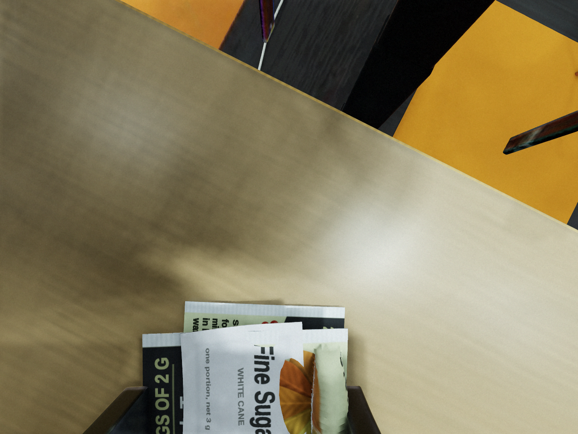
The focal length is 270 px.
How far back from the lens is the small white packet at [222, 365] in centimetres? 8.4 cm
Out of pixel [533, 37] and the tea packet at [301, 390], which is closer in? the tea packet at [301, 390]
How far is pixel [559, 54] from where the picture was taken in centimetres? 86.2 cm
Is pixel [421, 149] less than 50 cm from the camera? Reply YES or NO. NO
